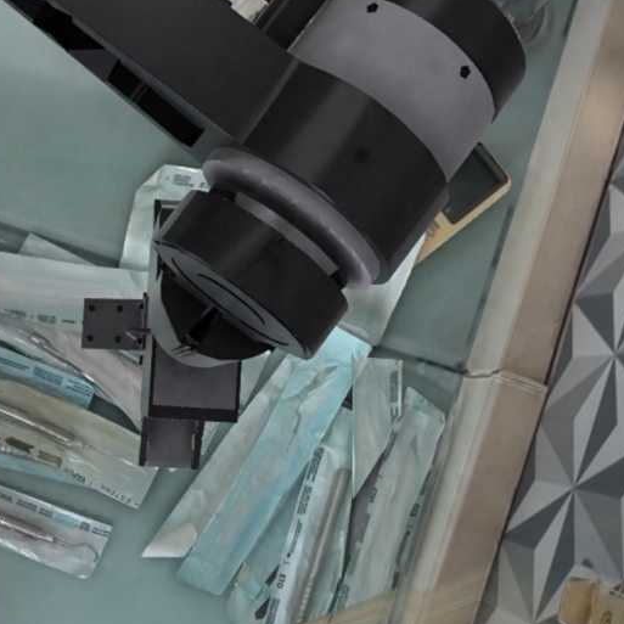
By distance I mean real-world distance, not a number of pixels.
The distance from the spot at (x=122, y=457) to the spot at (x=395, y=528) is 19.2 cm.
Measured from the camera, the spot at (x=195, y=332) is 32.3 cm away.
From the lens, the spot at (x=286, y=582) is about 64.7 cm away.
